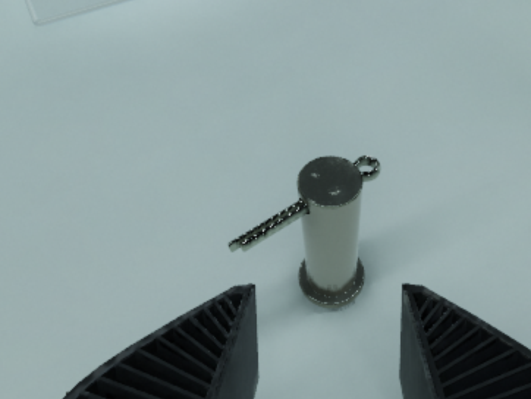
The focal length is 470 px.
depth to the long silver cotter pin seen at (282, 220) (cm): 13
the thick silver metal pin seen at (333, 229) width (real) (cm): 2
